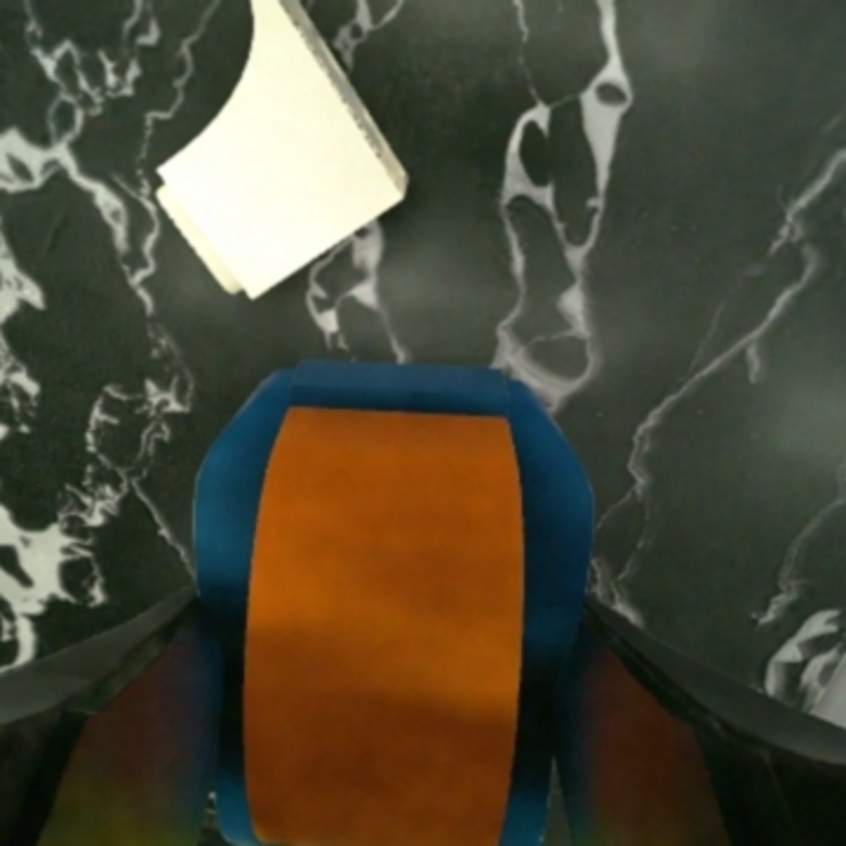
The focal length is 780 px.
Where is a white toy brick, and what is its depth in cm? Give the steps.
Location: (252, 163)
Edges: (164, 209), (350, 84)
Size in pixels = √((350 - 164)² + (209 - 84)²) = 224 px
Actual size ≈ 4.7 cm
Depth = focal length × actual size / size in pixels = 780 × 4.7 / 224 = 16.4 cm
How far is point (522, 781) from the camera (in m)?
0.130
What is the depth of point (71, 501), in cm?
23.0
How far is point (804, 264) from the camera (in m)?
0.186
